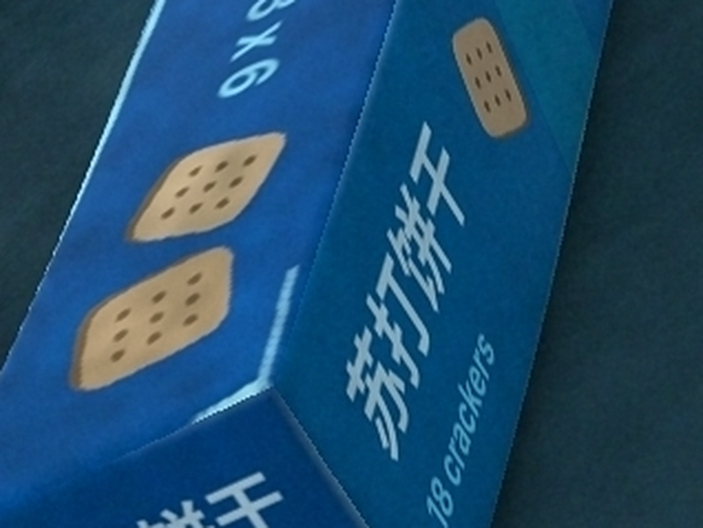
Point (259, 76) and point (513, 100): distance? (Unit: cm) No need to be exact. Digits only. 3
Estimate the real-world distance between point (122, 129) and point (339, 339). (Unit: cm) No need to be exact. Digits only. 8
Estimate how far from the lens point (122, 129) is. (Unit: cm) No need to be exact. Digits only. 48
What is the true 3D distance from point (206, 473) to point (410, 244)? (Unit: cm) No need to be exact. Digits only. 4
